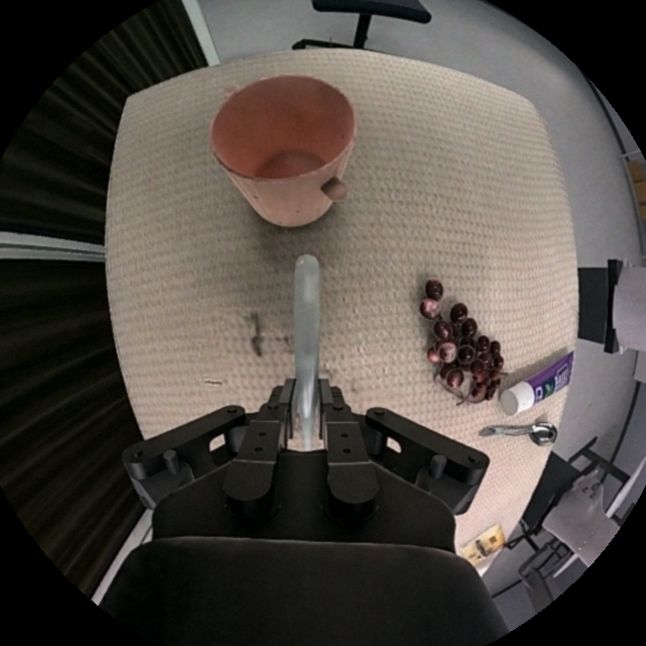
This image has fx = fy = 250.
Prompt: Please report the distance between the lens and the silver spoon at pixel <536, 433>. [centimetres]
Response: around 24cm

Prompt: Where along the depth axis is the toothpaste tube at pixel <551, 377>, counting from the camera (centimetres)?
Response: around 21cm

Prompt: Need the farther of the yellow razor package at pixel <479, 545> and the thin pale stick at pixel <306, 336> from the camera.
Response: the yellow razor package

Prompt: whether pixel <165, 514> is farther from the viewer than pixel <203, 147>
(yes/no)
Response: no

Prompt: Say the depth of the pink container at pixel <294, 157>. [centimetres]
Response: around 19cm

